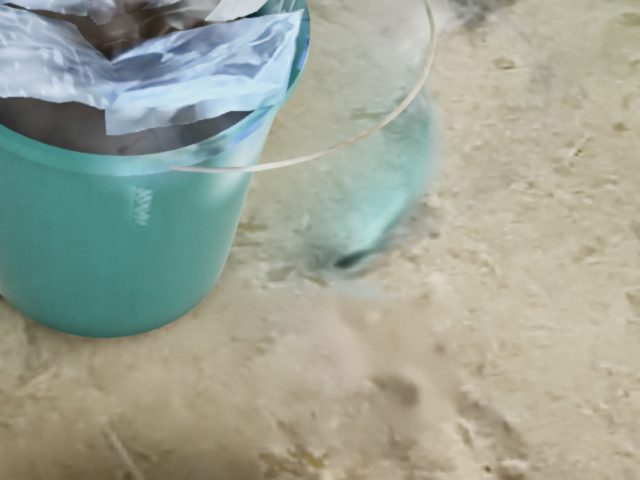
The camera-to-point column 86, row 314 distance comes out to 1.21 m.
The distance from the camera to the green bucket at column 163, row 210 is 1.10 m.
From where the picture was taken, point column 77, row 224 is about 1.10 m away.
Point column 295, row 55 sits 1.11 m from the camera.
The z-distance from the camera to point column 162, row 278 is 1.19 m.
